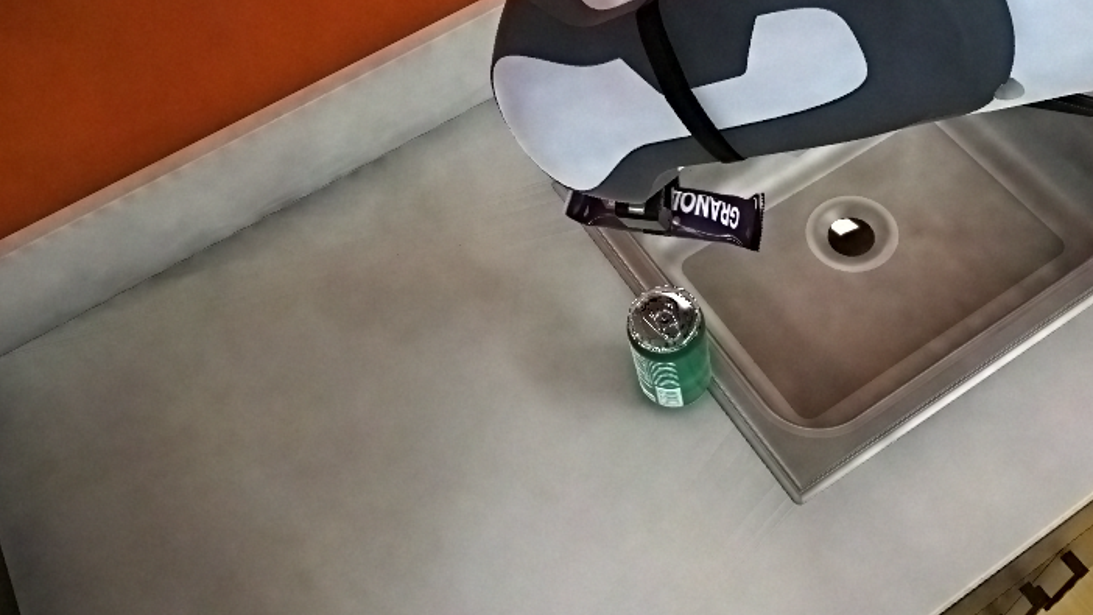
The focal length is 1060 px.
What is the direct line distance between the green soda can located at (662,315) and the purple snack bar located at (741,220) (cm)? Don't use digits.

Nine centimetres.

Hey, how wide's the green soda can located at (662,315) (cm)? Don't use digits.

Six centimetres.

